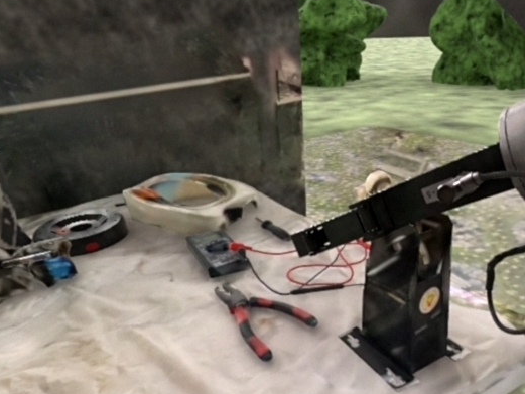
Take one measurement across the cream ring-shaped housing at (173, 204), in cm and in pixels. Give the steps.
Physical span: about 26.0 cm
Edges: (125, 204), (258, 204)
Apparent span = 258 - 125 = 133 px
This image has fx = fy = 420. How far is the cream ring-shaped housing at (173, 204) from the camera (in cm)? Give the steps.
Distance = focal length * physical span / apparent span = 420 * 26.0 / 133 = 82.1 cm
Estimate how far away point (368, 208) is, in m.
0.25
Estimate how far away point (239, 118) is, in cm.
119.7
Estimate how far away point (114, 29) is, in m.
0.98
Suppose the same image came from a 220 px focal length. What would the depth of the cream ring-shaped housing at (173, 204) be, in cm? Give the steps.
Distance = focal length * physical span / apparent span = 220 * 26.0 / 133 = 43.0 cm
